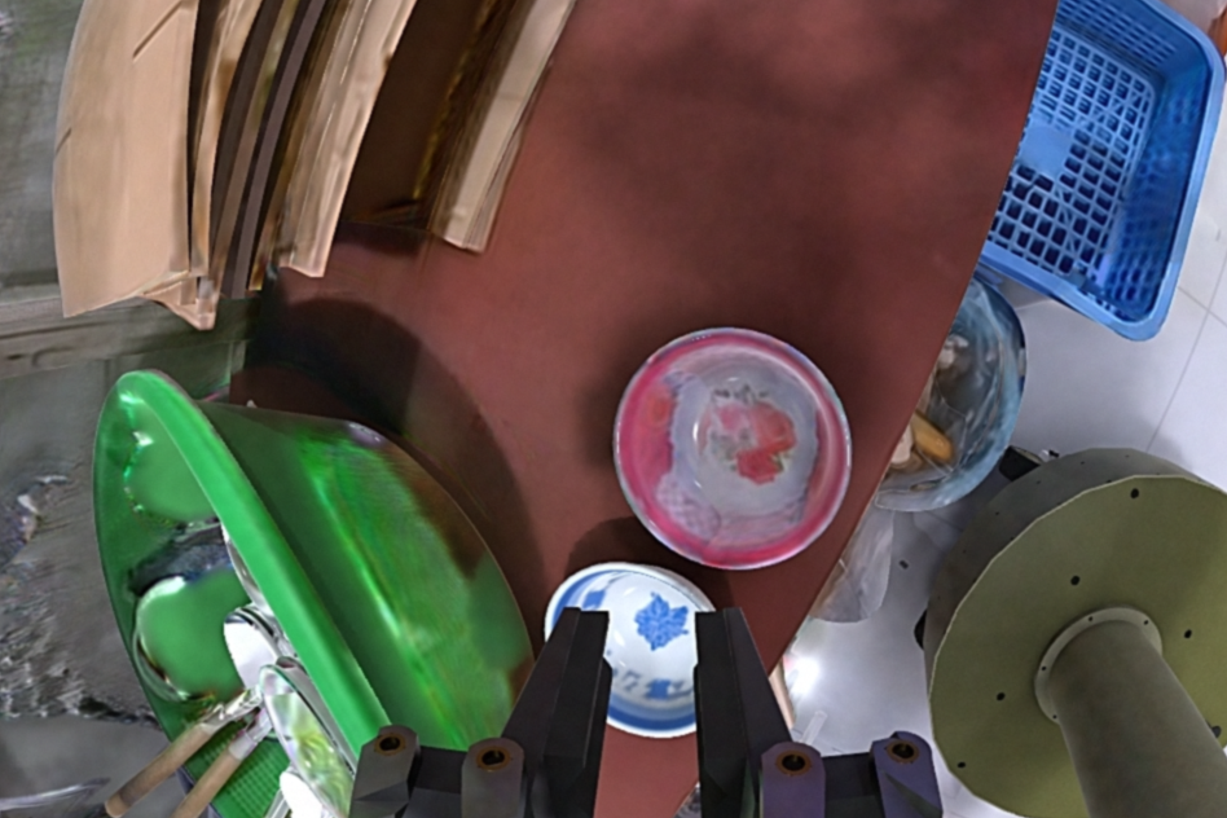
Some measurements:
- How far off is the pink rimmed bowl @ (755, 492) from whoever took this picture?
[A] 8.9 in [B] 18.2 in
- A
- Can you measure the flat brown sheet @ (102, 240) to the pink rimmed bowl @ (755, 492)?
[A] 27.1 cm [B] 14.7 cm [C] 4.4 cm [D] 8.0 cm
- A
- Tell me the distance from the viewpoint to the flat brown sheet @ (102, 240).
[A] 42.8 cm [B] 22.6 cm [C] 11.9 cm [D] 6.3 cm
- C
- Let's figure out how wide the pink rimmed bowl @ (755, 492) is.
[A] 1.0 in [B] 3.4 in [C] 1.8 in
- B
